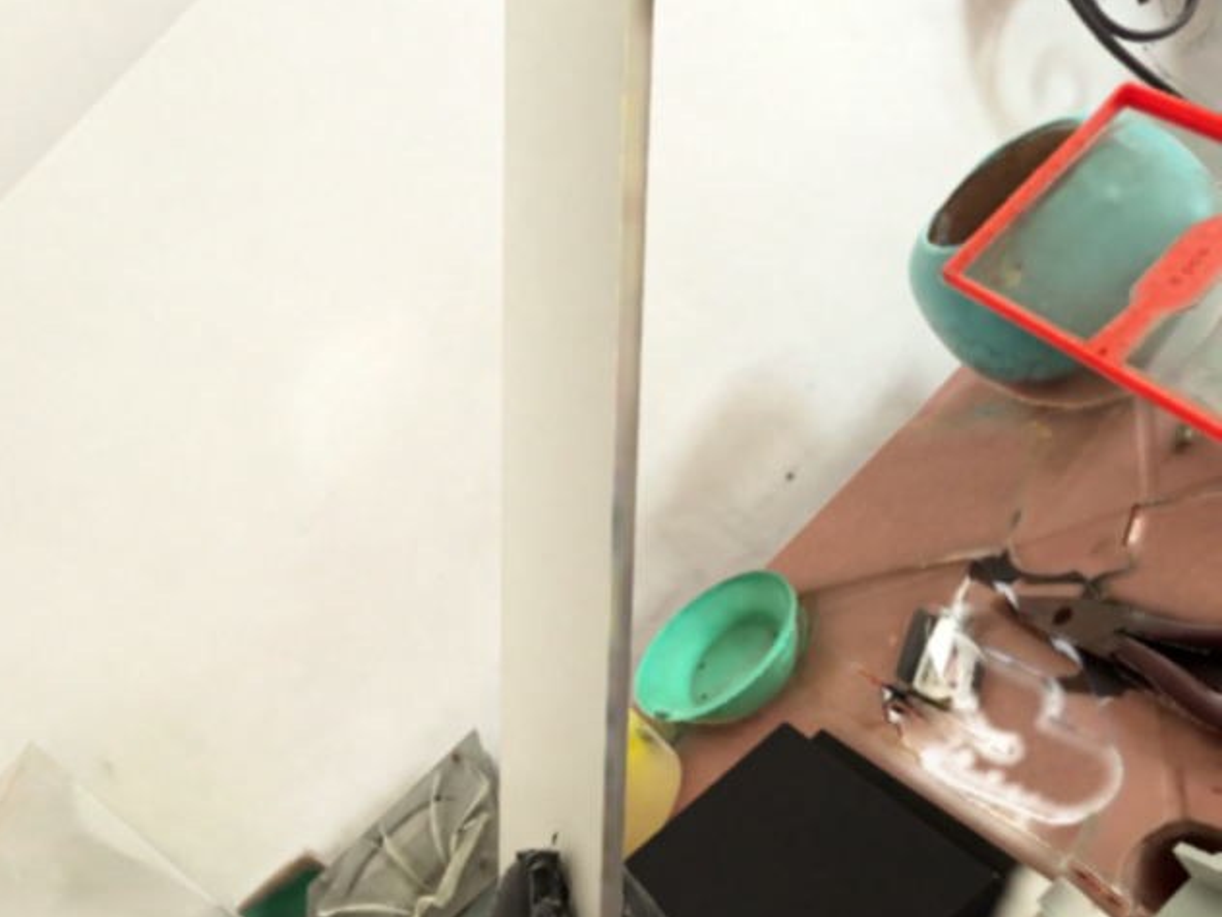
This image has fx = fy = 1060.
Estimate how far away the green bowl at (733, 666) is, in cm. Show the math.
Physical size ≈ 11.3 cm
Edge pixels: (661, 719), (792, 588)
Apparent size = √((792 − 661)² + (719 − 588)²) = 185 px
Depth = focal length × physical size ÷ apparent size = 1060 × 11.3 ÷ 185 = 64.7 cm
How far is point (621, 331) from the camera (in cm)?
4.9
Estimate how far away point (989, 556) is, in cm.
58.9
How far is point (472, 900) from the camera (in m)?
0.61
